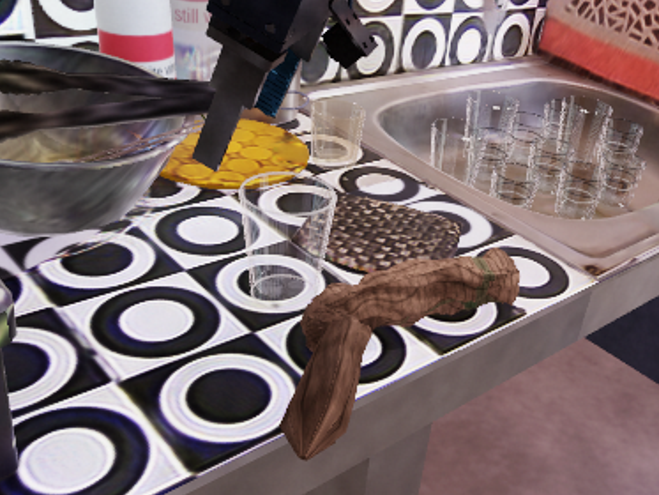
<question>Quick one: depth of the bent brown roll near x=423, y=281, in cm? Roughly is fine. Reply in plain English.</question>
<answer>The bent brown roll near x=423, y=281 appears at a camera distance of 55 cm.</answer>
<question>Depth estimate for the white bottle near x=143, y=16, please. Use cm. Roughly is fine. Reply in plain English.</question>
<answer>The distance from the camera to the white bottle near x=143, y=16 comes out to 79 cm.</answer>
<question>How far off is the clear cup near x=301, y=205 from whoever took this picture, in cm? Roughly is fine. Reply in plain English.</question>
<answer>In camera coordinates, the clear cup near x=301, y=205 has a depth of 61 cm.</answer>
<question>how far away is the clear cup near x=301, y=205 from the white bottle near x=143, y=16
Use cm. Roughly is fine. Reply in plain English.</question>
<answer>The real-world distance between the white bottle near x=143, y=16 and the clear cup near x=301, y=205 is approximately 30 cm.</answer>
<question>In three-dimensional space, how far apart are the bent brown roll near x=423, y=281 and the point at x=647, y=156, in cm? Roughly is fine. Reply in plain English.</question>
<answer>The straight-line distance between the bent brown roll near x=423, y=281 and the point at x=647, y=156 is 72 cm.</answer>
<question>What is the distance between the camera and the point at x=647, y=156, in cm? Roughly is fine. Reply in plain English.</question>
<answer>The camera sees the point at x=647, y=156 at a depth of 112 cm.</answer>
<question>How far is the point at x=60, y=205 to the point at x=299, y=446, in cm? Roughly is fine. Reply in plain English.</question>
<answer>The direct distance between the point at x=60, y=205 and the point at x=299, y=446 works out to 29 cm.</answer>
<question>What's the distance to the point at x=264, y=57 from the camera position, in cm? Roughly is fine. Reply in plain English.</question>
<answer>In camera coordinates, the point at x=264, y=57 has a depth of 42 cm.</answer>
